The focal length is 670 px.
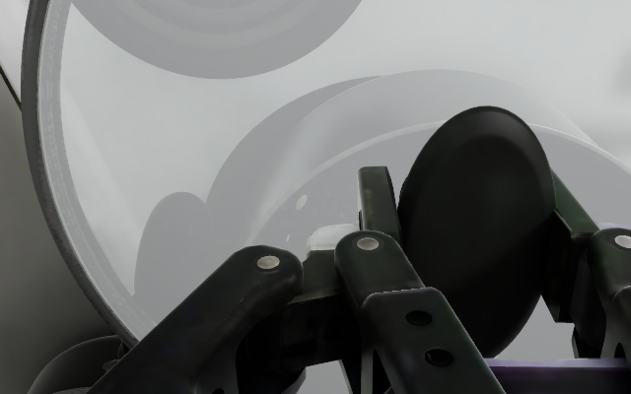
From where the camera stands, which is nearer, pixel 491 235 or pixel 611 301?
pixel 611 301

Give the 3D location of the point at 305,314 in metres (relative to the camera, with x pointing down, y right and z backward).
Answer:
(0.021, -0.002, -0.119)

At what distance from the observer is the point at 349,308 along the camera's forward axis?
0.401ft

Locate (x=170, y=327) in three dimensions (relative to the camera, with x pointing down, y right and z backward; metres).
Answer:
(0.020, -0.022, -0.102)

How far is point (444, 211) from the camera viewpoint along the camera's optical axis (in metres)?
0.14

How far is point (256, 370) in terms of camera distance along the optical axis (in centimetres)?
12.7

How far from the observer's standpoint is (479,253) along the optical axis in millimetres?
145

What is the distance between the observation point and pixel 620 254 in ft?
0.39

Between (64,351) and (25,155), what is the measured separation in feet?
0.47

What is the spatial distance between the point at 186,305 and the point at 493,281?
72mm

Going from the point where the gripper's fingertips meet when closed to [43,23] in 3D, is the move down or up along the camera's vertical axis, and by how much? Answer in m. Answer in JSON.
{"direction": "up", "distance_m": 0.046}

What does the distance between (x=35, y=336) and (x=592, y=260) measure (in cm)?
42.2

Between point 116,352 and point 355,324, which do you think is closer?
point 355,324

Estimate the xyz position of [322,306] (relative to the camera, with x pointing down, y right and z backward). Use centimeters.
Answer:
(2.0, 0.1, -12.0)

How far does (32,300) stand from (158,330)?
15.18 inches

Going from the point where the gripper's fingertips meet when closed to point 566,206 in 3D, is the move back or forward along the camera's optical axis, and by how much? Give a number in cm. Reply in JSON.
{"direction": "back", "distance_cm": 2.8}

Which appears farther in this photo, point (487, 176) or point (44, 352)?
point (44, 352)

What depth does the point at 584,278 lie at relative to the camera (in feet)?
0.43

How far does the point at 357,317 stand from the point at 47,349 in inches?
16.17

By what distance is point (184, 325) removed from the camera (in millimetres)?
103

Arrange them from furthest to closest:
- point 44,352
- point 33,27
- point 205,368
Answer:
point 44,352 > point 33,27 > point 205,368

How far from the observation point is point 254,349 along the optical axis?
124 millimetres

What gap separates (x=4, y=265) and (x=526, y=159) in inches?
15.36

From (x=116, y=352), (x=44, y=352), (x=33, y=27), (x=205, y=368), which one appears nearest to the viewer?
(x=205, y=368)

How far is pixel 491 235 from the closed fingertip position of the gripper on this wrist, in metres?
0.03

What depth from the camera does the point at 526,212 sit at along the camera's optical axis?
14.1 cm

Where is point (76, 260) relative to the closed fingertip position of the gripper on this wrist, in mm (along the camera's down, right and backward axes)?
(19, -107, -33)
